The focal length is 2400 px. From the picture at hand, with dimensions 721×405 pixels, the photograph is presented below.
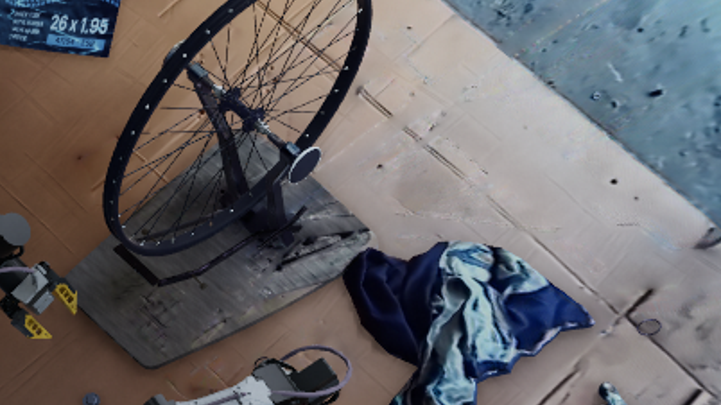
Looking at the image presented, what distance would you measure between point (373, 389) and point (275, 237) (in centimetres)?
30.6

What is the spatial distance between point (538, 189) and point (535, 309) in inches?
9.80

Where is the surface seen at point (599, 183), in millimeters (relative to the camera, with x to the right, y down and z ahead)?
(419, -33, 4210)

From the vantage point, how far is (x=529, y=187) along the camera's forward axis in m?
4.21

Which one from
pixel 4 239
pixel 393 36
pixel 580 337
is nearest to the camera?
pixel 4 239

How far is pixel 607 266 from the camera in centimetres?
413.6

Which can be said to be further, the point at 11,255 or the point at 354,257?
the point at 354,257

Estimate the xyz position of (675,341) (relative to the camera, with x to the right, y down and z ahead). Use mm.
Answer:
(532, 235, 4067)

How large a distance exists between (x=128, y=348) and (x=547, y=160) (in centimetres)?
80.9

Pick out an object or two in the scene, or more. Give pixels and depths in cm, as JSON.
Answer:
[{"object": "black tyre packaging", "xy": [72, 11], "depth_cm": 438.8}, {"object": "blue rag", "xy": [472, 318], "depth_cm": 403.5}, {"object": "black wheel truing stand", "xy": [257, 246], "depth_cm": 407.1}]

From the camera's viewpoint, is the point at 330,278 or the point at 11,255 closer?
the point at 11,255

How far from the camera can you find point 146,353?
406.4cm

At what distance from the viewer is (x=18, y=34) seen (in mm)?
4373

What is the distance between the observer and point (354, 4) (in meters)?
4.39

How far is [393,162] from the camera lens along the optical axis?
166.94 inches

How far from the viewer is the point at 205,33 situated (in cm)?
360.8

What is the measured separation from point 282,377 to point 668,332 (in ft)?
2.46

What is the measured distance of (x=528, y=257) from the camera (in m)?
4.15
